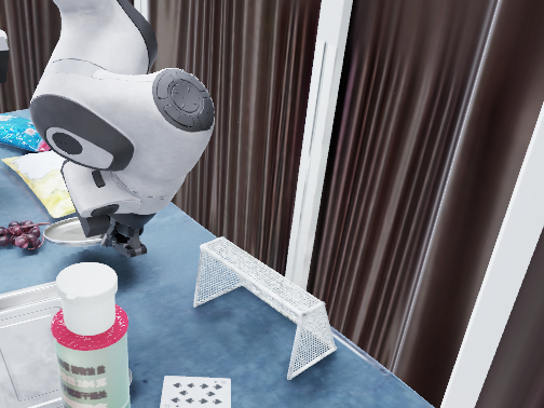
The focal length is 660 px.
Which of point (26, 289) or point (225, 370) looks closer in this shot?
point (225, 370)

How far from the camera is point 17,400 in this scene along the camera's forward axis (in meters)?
0.765

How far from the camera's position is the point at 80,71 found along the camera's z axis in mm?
662

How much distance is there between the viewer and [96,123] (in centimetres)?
65.5

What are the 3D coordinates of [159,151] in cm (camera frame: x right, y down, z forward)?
(-11.4, -5.1, 67.3)

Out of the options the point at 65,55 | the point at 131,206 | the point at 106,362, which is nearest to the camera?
the point at 106,362

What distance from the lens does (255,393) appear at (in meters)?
0.816

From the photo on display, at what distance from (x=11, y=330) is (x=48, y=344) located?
0.196 feet

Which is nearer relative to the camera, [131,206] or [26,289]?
[131,206]

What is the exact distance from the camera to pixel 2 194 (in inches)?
46.77

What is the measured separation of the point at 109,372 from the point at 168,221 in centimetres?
57.0

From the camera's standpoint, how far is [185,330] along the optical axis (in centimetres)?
90.9

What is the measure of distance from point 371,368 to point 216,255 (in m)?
0.259

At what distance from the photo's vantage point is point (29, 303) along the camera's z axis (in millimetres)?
924

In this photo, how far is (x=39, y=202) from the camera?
117.7 cm

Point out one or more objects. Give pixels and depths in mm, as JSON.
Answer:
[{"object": "small white tub", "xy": [85, 321], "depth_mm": 578}, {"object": "white playing card", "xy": [172, 397], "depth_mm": 793}, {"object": "white mesh rack", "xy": [267, 290], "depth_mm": 825}]

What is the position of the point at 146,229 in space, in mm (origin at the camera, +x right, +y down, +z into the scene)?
(-217, 45, 1131)

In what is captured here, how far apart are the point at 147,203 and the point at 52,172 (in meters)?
0.499
